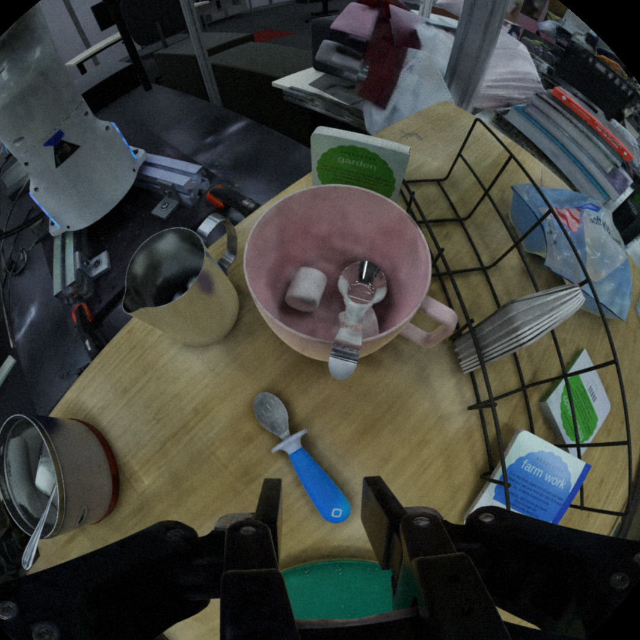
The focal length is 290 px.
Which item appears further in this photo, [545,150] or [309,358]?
[545,150]

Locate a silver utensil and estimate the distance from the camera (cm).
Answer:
[360,278], 26.6 cm

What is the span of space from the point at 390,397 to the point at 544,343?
195 millimetres

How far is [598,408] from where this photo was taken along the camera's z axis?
21.6cm

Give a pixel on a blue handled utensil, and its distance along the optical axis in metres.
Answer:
[333,509], 0.189 metres

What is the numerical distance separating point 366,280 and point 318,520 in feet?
0.712

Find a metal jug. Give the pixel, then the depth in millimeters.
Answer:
[156,281], 232 millimeters

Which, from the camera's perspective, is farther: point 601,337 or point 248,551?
point 601,337

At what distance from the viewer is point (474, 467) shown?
0.215 m

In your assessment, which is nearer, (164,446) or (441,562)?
(441,562)

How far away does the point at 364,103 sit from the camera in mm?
570

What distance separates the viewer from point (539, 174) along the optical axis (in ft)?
1.174

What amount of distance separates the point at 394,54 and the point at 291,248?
56.2 centimetres

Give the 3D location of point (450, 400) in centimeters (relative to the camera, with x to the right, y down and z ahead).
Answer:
(11.8, 7.1, 23.7)

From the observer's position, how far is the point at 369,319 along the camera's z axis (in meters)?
0.226

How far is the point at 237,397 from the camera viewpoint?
23.7 centimetres

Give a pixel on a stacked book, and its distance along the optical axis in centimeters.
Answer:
(552, 130), 38.1 centimeters

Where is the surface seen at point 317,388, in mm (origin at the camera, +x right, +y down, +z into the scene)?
(-2, 58, 241)

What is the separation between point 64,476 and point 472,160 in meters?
0.599

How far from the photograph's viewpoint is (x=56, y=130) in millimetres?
168

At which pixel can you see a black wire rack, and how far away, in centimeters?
[469,322], 20.5 centimeters

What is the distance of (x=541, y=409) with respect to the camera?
0.231 metres
